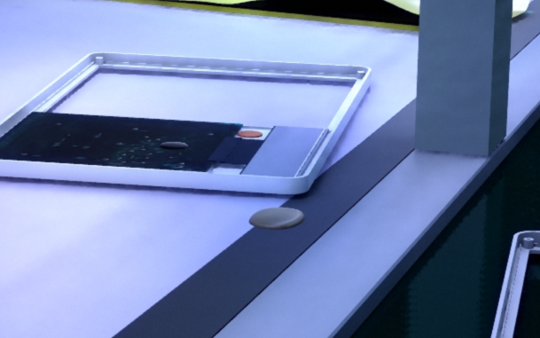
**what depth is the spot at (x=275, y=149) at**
107.2 centimeters.

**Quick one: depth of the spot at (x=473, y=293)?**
90.2 centimeters.

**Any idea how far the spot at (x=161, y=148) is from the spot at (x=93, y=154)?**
3.6 centimeters.

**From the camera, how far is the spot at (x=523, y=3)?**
149.3 centimeters.

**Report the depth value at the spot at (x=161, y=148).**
106.7 centimeters.

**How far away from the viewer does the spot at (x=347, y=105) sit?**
115.6 centimeters.

